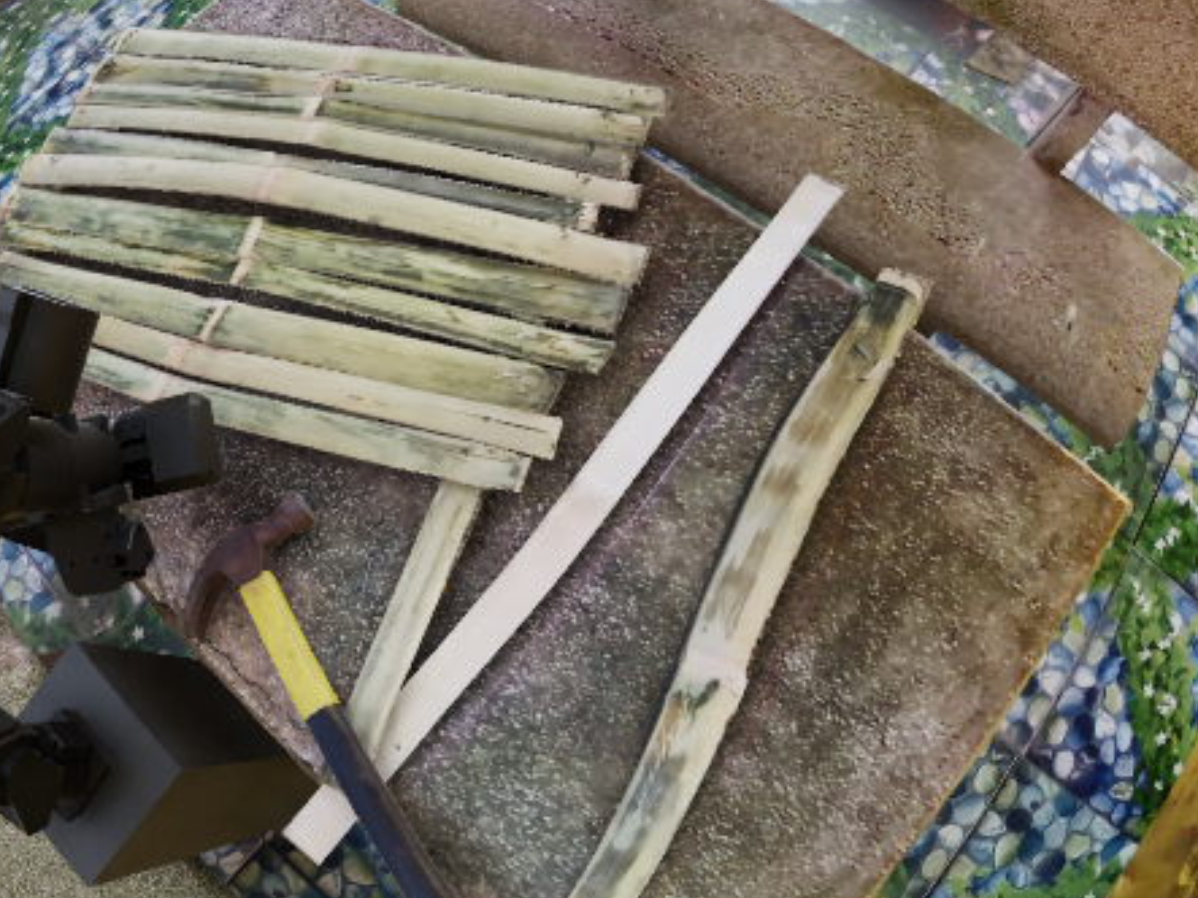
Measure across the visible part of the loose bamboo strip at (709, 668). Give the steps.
Actual size: about 5.3 cm
Edge pixels: (673, 651), (746, 686)
Size in the image = sqrt((746 - 673)^2 + (686 - 651)^2) = 81 px
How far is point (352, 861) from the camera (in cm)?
101.8
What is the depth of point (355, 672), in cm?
53.2
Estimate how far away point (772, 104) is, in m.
0.939
